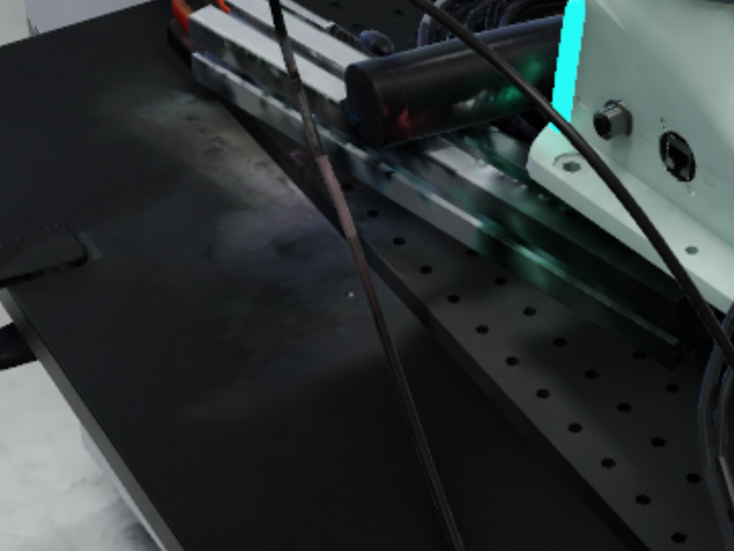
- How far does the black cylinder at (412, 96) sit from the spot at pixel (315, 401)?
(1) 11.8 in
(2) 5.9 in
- 2
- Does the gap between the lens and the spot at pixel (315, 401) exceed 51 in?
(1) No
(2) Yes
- 1
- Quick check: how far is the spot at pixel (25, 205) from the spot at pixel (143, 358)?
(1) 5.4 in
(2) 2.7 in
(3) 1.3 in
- 1
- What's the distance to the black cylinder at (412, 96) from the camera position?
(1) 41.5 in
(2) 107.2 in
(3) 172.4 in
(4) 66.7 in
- 1
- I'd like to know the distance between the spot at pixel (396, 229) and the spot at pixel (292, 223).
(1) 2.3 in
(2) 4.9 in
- 1
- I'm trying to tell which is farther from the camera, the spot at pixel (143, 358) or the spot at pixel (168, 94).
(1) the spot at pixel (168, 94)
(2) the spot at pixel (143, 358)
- 1
